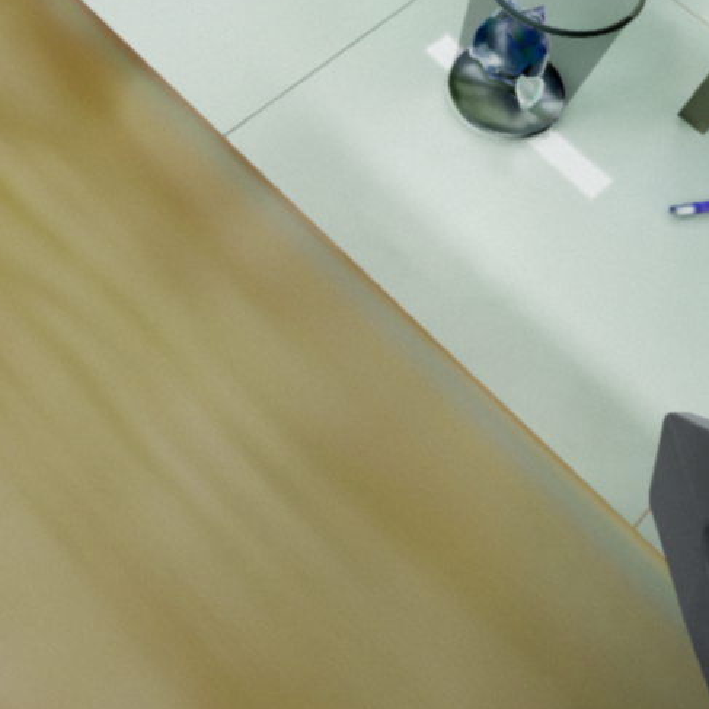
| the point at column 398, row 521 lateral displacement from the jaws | right 0.03 metres |
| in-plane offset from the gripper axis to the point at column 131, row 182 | left 0.09 metres, then down 0.05 metres |
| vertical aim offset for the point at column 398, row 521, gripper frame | down 0.16 metres |
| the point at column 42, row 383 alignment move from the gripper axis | left 0.11 metres, then down 0.11 metres |
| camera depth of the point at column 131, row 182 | 0.38 metres |
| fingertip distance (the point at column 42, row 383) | 0.26 metres |
